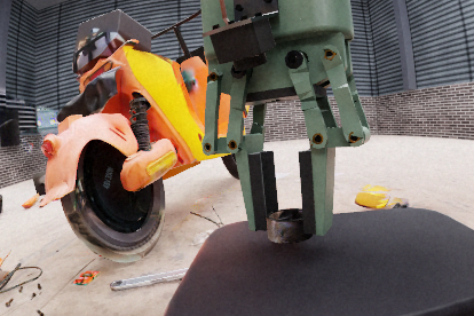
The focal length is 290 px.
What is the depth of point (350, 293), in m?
0.13
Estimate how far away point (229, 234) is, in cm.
23.0
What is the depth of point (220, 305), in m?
0.13
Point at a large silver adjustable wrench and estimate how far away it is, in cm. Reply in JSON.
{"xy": [129, 284], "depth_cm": 56.6}
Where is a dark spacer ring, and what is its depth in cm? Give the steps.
Location: (286, 229)
Opposite edges: (268, 229), (303, 224)
Size in the image = √((303 − 268)² + (229 − 224)²) = 35 px
True size ≈ 2.2 cm
Distance = focal length × true size / size in the image = 290 × 2.2 / 35 = 18.2 cm
